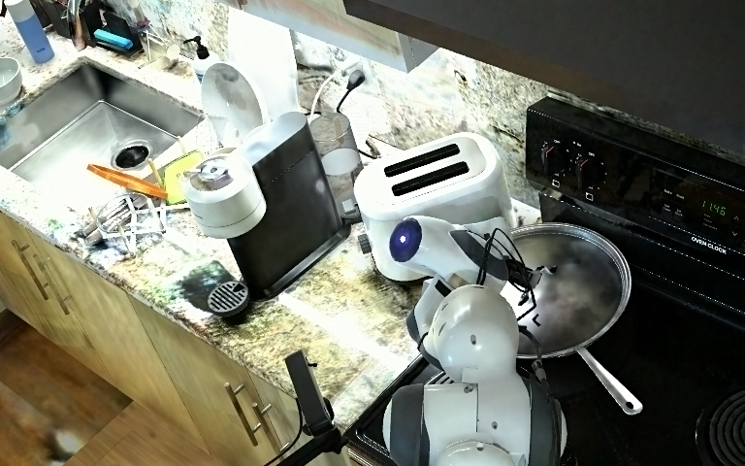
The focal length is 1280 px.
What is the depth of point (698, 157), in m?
2.049
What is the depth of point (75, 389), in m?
3.705
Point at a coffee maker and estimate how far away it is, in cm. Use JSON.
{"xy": [287, 189], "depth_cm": 244.8}
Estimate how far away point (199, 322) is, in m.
2.524
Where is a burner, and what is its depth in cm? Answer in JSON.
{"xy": [725, 415], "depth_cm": 201.2}
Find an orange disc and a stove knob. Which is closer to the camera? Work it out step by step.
Orange disc: pixel (134, 184), depth ≈ 269.9 cm
Stove knob: pixel (584, 170), depth ≈ 215.3 cm
Compare the depths: 215.3 < 269.9
Answer: stove knob
